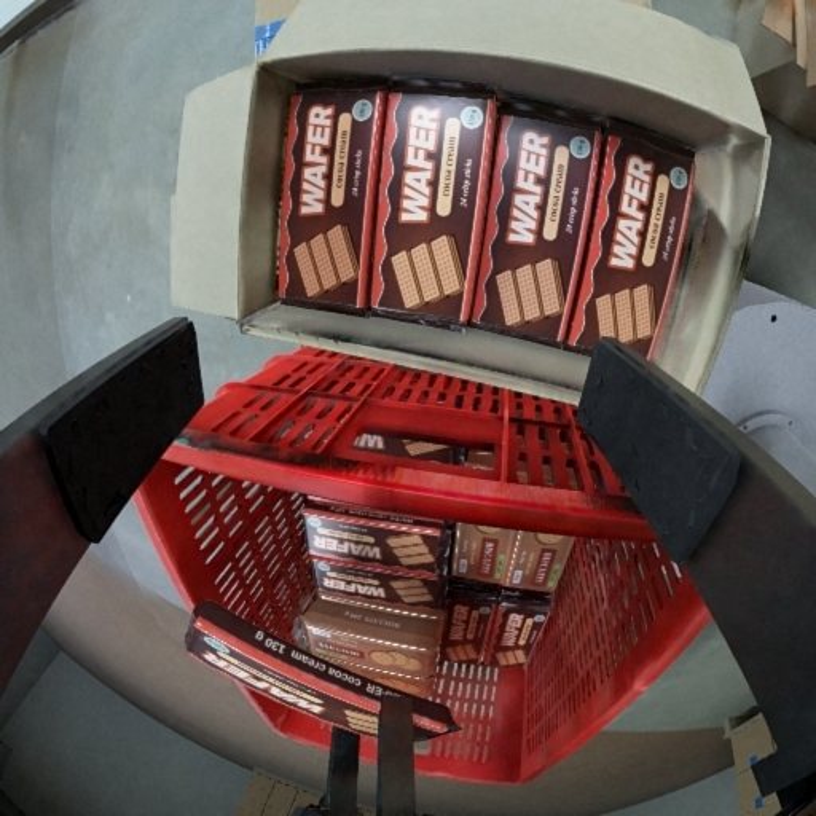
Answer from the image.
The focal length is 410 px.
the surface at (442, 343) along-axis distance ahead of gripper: 0.215 metres
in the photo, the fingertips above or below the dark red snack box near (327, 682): above
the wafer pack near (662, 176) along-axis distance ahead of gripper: 0.217 metres
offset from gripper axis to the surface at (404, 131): right: 0.006 metres, up: 0.102 metres
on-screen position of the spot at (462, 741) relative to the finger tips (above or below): below
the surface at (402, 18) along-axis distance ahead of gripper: 0.214 metres
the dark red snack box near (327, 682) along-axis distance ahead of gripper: 0.025 metres
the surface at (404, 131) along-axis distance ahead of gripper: 0.250 metres
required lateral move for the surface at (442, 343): right
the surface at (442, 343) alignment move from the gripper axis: right: 0.035 metres, down: 0.066 metres
